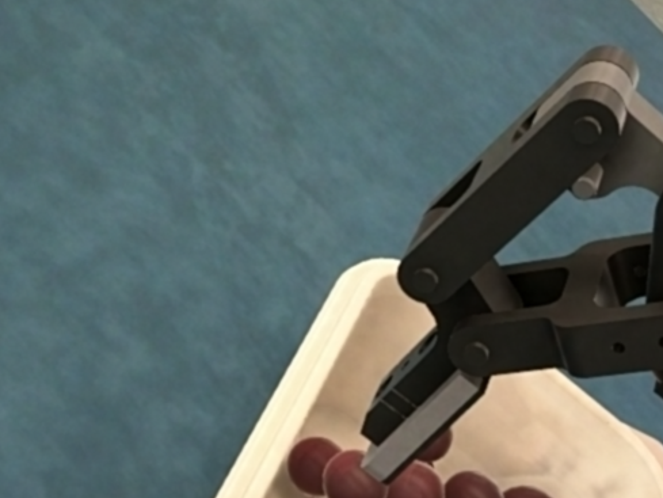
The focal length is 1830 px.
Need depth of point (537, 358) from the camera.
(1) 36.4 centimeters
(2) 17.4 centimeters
1
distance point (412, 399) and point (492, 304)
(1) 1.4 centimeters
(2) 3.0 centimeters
2
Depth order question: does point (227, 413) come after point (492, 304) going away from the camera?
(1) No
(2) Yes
2
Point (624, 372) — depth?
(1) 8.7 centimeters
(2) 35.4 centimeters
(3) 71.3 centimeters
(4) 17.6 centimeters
2
